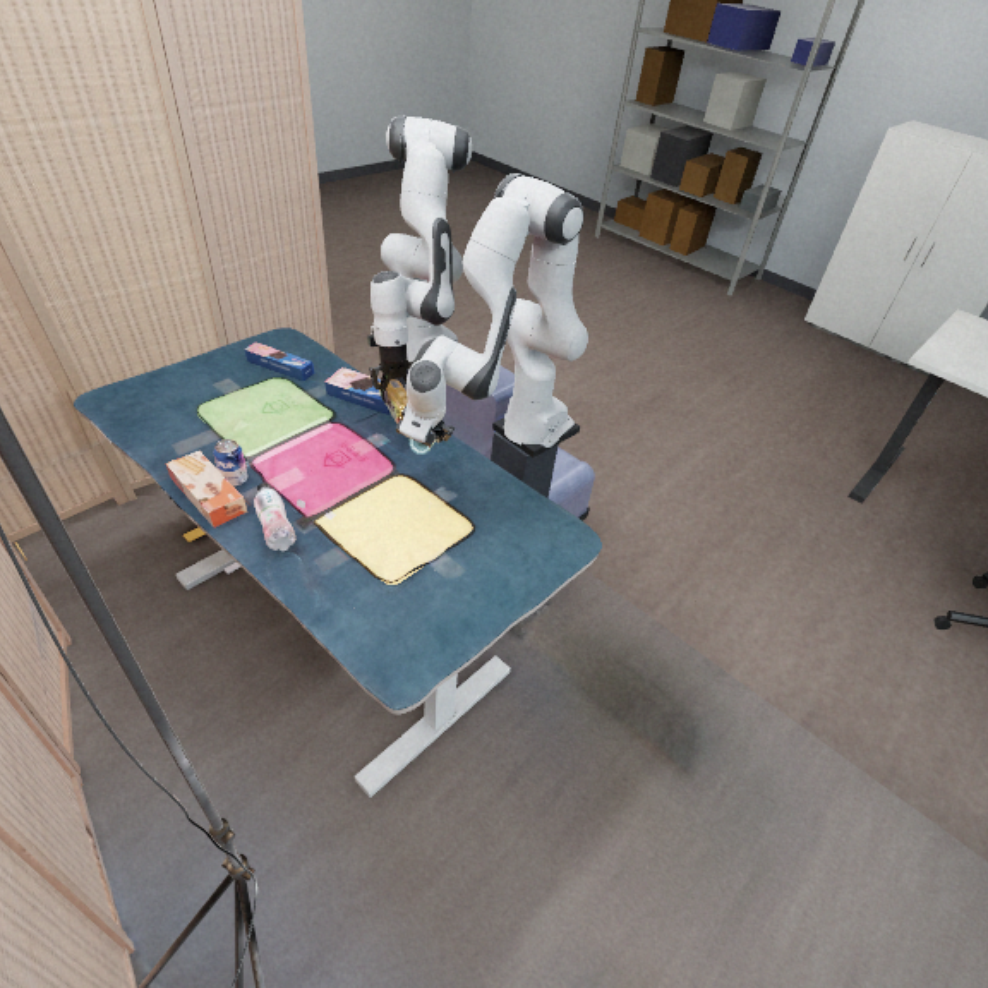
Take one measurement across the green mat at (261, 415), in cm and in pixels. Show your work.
Actual span ~ 36.7 cm
Endpoints: (199, 418), (335, 413)
Span in pixels = sqrt((335 - 199)**2 + (418 - 413)**2) = 136 px
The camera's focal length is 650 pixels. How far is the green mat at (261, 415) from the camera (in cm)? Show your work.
Distance from the camera = focal length * actual span / span in pixels = 650 * 36.7 / 136 = 175.4 cm
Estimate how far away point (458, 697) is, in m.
2.038
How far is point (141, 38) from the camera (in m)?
1.746
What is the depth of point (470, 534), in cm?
160.2
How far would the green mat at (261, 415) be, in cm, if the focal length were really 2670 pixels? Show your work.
Distance from the camera = focal length * actual span / span in pixels = 2670 * 36.7 / 136 = 720.5 cm
